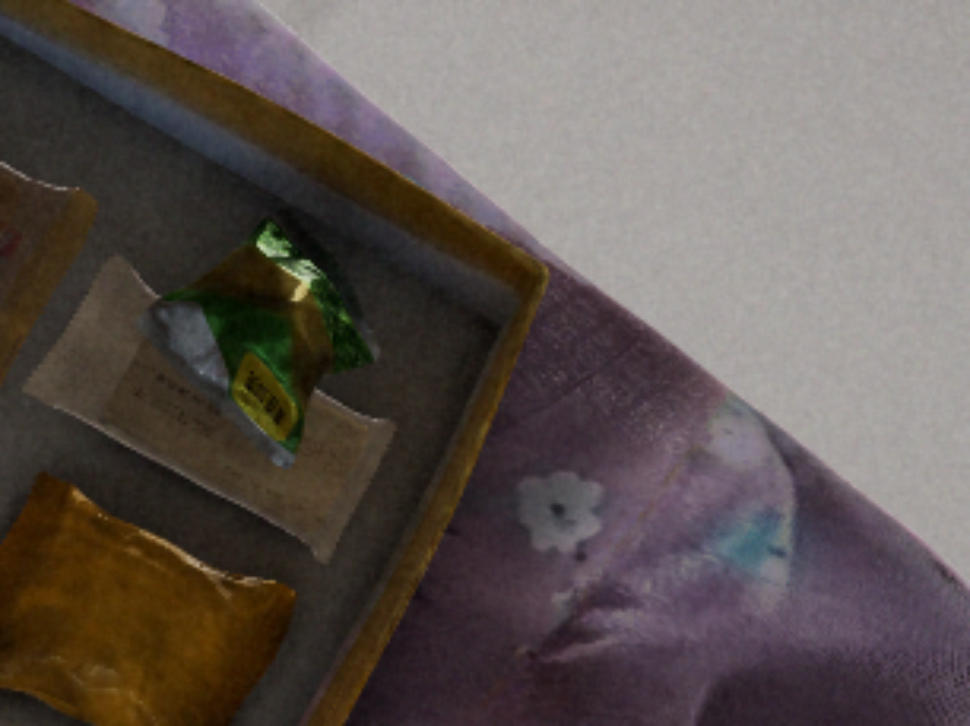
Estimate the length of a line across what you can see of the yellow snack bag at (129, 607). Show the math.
Real size: about 5.2 cm
Edges: (80, 719), (161, 539)
Apparent size = sqrt((161 - 80)^2 + (719 - 539)^2) = 197 px
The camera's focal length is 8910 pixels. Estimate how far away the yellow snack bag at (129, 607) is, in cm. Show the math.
Depth = focal length * real size / apparent size = 8910 * 5.2 / 197 = 235.2 cm
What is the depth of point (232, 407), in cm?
229.6
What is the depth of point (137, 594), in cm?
228.6
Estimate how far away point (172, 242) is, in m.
2.343
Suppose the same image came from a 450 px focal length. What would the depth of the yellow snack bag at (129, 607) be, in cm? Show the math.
Depth = focal length * real size / apparent size = 450 * 5.2 / 197 = 11.9 cm
